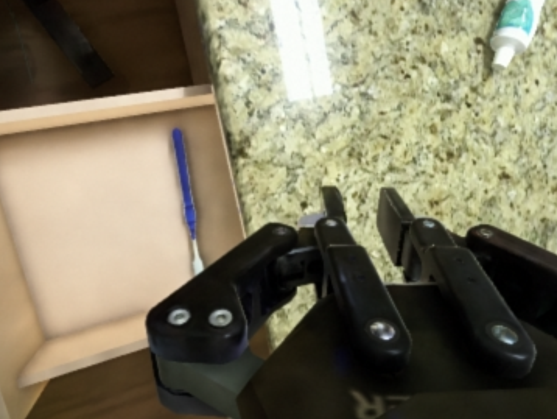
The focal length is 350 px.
How far to the left or right of where the gripper is pointing is the spot at pixel 105,165? Left by 248 mm
How much further along its pointing direction must the tool tip go to reach the level of the spot at pixel 105,165? About 225 mm
